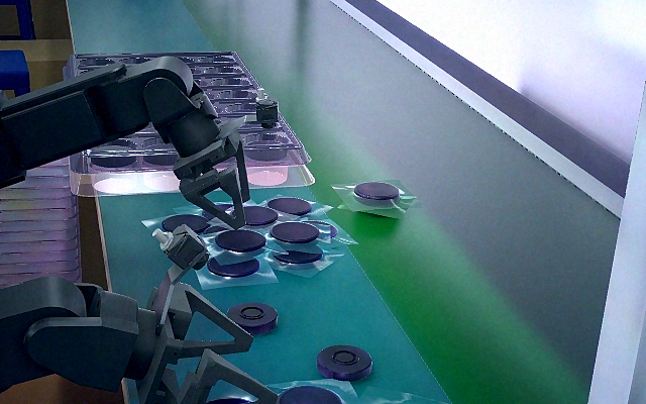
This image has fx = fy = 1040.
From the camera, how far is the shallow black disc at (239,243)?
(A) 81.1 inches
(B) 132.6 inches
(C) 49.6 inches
(C) 49.6 inches

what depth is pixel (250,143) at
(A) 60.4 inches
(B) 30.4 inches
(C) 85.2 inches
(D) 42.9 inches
(A) 60.4 inches

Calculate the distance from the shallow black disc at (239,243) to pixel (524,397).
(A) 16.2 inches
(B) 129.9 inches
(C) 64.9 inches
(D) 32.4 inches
(A) 16.2 inches

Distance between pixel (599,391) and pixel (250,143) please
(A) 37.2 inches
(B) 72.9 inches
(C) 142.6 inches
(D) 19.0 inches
(A) 37.2 inches

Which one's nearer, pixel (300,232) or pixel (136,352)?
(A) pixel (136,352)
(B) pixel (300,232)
(A) pixel (136,352)

